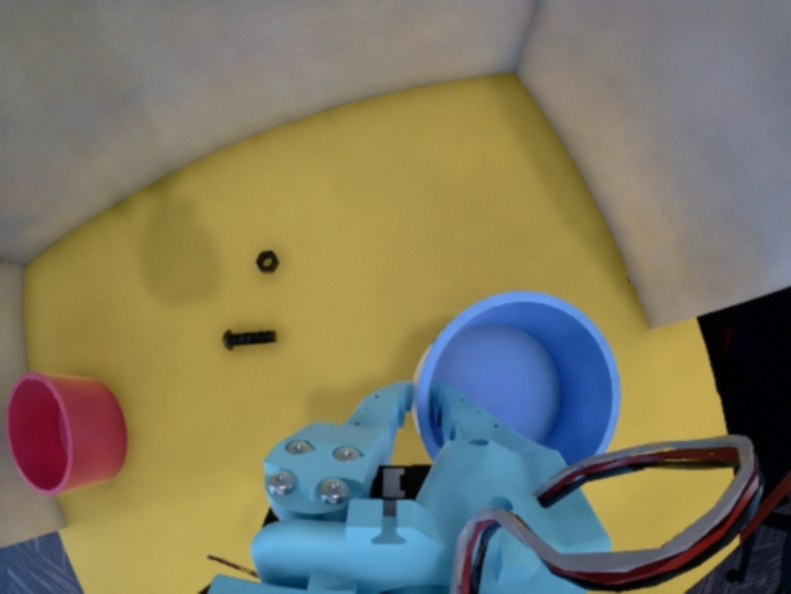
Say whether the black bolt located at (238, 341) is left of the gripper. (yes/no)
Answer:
yes
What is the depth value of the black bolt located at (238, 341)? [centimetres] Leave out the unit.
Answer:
21.4
